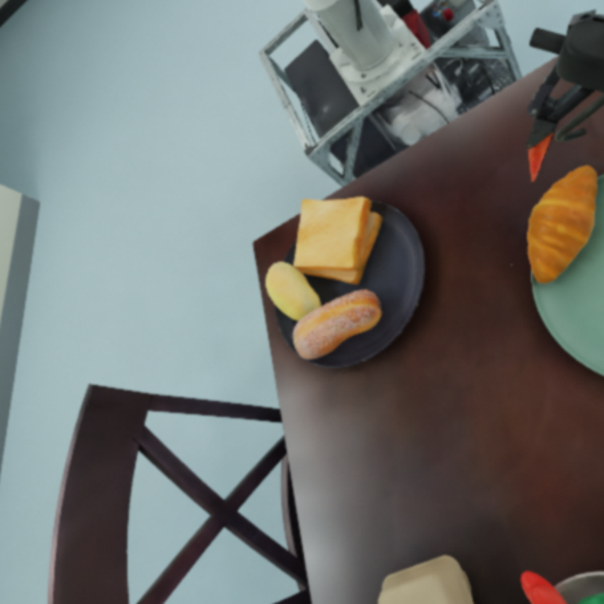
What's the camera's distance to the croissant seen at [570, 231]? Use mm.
Close to 483 millimetres.
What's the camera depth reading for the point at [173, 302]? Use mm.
I'd say 2243 millimetres.
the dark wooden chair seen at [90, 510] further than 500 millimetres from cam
Yes
